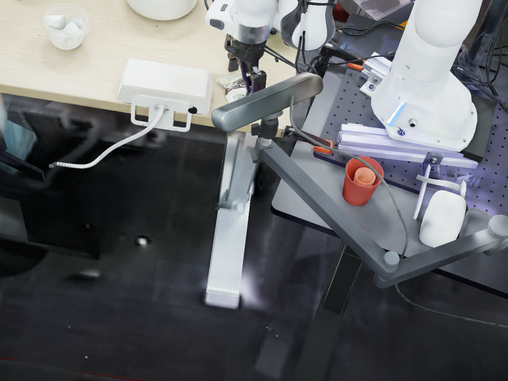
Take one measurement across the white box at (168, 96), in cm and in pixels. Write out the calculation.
Actual span ≈ 18.6 cm
Edge pixels: (118, 89), (210, 103)
Span in the image = √((210 − 118)² + (103 − 89)²) = 93 px
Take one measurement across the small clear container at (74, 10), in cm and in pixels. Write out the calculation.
Actual span ≈ 9.6 cm
Edge pixels: (56, 4), (78, 45)
Span in the image = √((78 − 56)² + (45 − 4)²) = 47 px
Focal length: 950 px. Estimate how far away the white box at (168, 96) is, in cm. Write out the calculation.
Distance from the camera = focal length × actual span ÷ span in the image = 950 × 18.6 ÷ 93 = 190.0 cm
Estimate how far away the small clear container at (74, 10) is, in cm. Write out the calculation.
Distance from the camera = focal length × actual span ÷ span in the image = 950 × 9.6 ÷ 47 = 194.0 cm
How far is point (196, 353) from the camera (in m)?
2.447
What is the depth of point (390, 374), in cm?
248.7
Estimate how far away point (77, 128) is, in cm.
281.8
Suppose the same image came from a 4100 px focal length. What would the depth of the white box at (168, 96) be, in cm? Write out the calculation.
Distance from the camera = focal length × actual span ÷ span in the image = 4100 × 18.6 ÷ 93 = 820.0 cm
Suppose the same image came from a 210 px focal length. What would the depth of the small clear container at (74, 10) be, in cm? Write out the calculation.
Distance from the camera = focal length × actual span ÷ span in the image = 210 × 9.6 ÷ 47 = 42.9 cm
